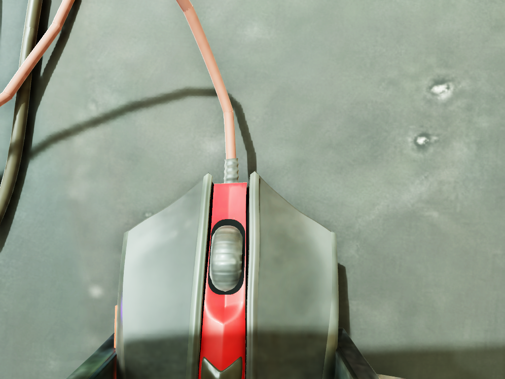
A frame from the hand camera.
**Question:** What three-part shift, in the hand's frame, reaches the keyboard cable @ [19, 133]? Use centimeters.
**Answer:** Left 8.5 centimeters, up 7.8 centimeters, forward 1.4 centimeters.

